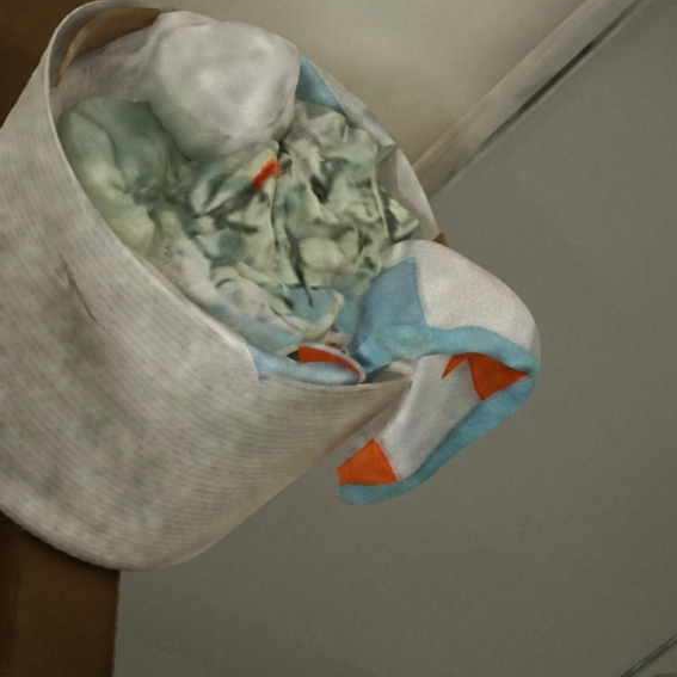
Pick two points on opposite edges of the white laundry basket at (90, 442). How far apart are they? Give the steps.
True size ≈ 40.4 cm
Edge pixels: (4, 122), (251, 514)
Size in pixels = √((251 − 4)² + (514 − 122)²) = 463 px
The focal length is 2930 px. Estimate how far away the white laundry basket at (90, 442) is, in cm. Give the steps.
Depth = focal length × true size ÷ size in pixels = 2930 × 40.4 ÷ 463 = 255.7 cm
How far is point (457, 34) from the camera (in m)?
2.923
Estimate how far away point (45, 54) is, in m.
2.467
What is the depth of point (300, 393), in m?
2.420
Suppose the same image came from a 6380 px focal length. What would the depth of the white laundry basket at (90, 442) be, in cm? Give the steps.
Depth = focal length × true size ÷ size in pixels = 6380 × 40.4 ÷ 463 = 556.7 cm
